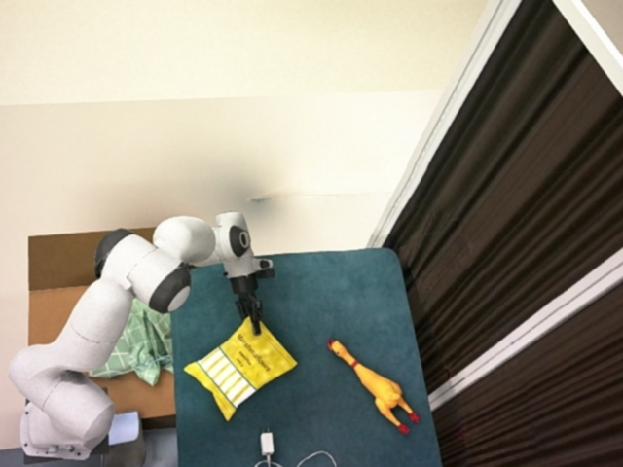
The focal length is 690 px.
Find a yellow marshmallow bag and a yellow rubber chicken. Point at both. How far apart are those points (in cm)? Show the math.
Yellow marshmallow bag: pixel (230, 364), depth ≈ 185.0 cm
Yellow rubber chicken: pixel (386, 395), depth ≈ 191.0 cm
Gap in the image plane ≈ 44.0 cm
Depth gap = 191.0 - 185.0 = 6.0 cm
Straight-line distance = √(gap in the image plane² + depth gap²) = √(44.0² + 6.0²) = 44.4 cm
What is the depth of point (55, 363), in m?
1.410
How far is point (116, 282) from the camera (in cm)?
139.1
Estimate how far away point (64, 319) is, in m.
2.115
